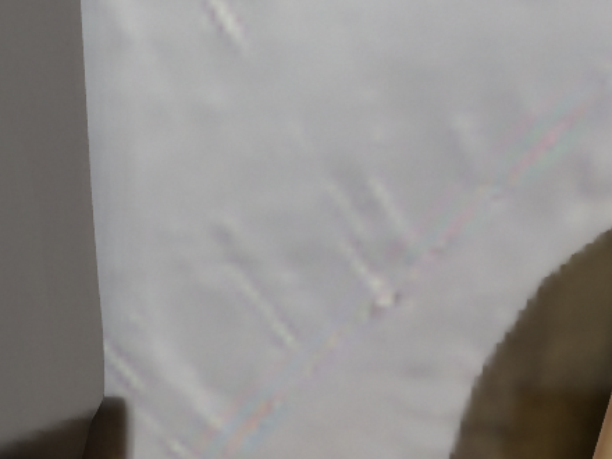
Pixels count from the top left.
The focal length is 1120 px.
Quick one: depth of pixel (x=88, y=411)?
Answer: 0.171 m.
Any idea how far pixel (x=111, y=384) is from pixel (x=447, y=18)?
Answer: 0.076 m.
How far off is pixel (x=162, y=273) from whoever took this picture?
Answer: 0.168 m.
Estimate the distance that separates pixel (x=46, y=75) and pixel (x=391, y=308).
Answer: 0.065 m.
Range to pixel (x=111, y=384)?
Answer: 0.176 m.
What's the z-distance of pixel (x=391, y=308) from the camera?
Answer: 0.175 m.
